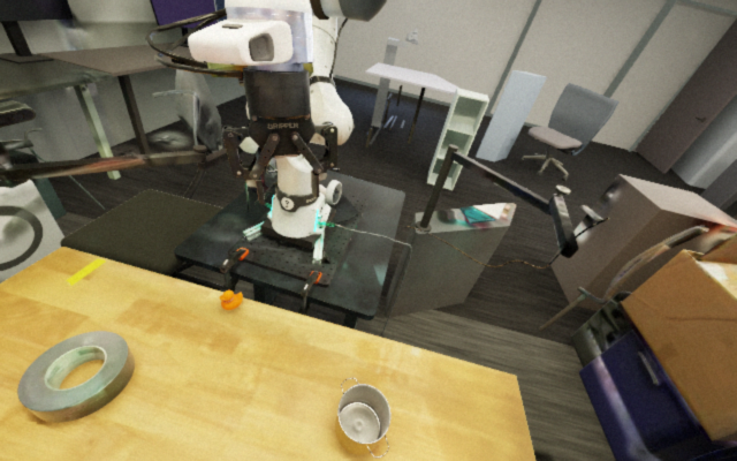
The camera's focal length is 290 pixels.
Ignore everything else; how wide is the metal container?
A) 10.0 centimetres
B) 15.2 centimetres
C) 22.9 centimetres
D) 6.7 centimetres
A) 10.0 centimetres
How far away from the viewer does the metal container sit?
A) 55.5 centimetres
B) 29.1 centimetres
C) 105.9 centimetres
A) 55.5 centimetres
